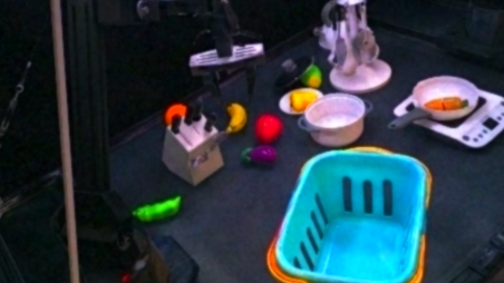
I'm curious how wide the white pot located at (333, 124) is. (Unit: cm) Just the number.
12.1
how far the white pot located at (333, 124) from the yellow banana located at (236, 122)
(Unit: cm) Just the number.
20.3
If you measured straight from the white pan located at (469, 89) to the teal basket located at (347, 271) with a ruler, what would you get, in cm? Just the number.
45.3
